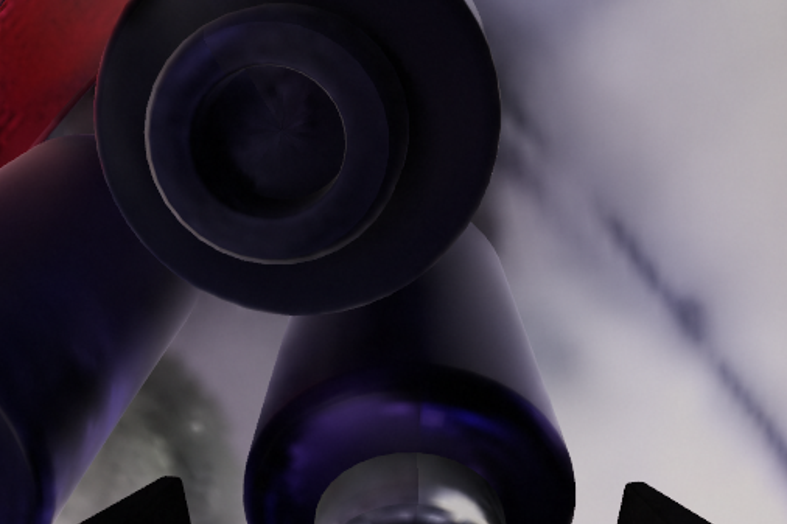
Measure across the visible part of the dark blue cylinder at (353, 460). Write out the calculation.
True size ≈ 4.6 cm
Endpoints: (242, 501), (547, 391)
Size in pixels = sqrt((547 - 242)^2 + (501 - 391)^2) = 324 px
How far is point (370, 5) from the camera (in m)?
0.07
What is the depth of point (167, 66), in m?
0.07
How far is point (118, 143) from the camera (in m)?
0.08
